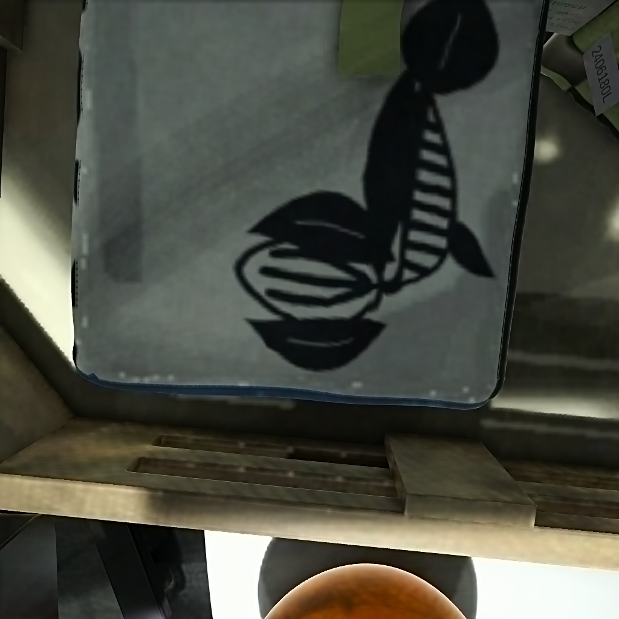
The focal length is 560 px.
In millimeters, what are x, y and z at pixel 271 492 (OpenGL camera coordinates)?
(-9, -44, -136)

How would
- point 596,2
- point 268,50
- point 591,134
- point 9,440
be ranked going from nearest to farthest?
point 268,50, point 596,2, point 9,440, point 591,134

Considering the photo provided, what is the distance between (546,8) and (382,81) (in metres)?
0.030

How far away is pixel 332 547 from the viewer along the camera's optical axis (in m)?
0.187

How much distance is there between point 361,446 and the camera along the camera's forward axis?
0.178m

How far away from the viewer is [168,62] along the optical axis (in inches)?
3.70

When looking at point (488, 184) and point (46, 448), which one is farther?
point (46, 448)

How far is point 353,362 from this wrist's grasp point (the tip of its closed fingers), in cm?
3.6

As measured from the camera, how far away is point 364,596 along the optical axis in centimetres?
14.6

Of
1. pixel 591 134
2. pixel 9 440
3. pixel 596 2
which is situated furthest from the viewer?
pixel 591 134

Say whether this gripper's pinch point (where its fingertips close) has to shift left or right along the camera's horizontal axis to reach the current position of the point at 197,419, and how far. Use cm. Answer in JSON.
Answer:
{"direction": "left", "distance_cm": 4.0}

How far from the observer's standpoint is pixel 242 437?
176 mm

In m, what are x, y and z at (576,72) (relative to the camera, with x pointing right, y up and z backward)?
(0.073, 0.064, -0.153)

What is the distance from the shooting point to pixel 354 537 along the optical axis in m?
0.132

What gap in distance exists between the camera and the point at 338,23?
0.306 ft

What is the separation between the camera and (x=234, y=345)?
98 mm

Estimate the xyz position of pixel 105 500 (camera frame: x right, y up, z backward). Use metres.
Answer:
(-0.048, -0.045, -0.133)

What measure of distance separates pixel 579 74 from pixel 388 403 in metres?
0.113

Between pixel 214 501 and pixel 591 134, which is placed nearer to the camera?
pixel 214 501

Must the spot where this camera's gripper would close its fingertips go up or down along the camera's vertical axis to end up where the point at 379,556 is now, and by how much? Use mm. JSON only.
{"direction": "down", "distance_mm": 50}

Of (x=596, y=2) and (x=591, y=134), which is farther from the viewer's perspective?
(x=591, y=134)

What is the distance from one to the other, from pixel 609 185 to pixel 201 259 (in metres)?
0.136

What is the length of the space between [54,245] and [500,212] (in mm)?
140

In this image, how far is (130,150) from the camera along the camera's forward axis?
0.314ft

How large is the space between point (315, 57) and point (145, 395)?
0.124 meters

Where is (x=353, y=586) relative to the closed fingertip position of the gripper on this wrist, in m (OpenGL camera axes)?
(0.008, -0.042, -0.080)

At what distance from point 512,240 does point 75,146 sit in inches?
5.46
